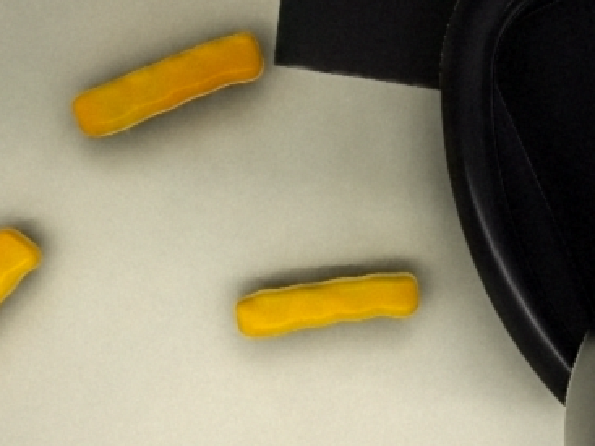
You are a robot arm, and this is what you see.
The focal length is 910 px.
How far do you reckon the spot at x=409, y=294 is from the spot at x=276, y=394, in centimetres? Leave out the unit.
5.3
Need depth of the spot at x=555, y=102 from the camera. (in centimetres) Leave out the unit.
25.7
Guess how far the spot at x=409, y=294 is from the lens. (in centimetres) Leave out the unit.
25.6
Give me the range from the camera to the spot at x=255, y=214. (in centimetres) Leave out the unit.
26.9
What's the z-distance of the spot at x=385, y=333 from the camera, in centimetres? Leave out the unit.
27.0
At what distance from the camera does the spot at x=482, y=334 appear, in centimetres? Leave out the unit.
26.8
